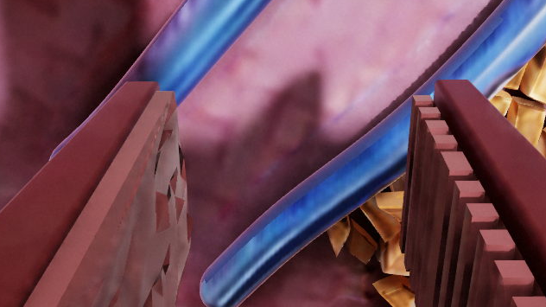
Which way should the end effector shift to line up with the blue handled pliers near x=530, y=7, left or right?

Right.

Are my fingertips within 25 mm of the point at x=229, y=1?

No.

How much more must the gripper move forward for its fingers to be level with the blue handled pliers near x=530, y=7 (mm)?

Approximately 46 mm.

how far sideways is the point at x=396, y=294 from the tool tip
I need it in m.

0.023 m right.

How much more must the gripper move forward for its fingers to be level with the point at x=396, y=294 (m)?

Approximately 0.049 m.

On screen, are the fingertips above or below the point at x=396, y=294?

Above.

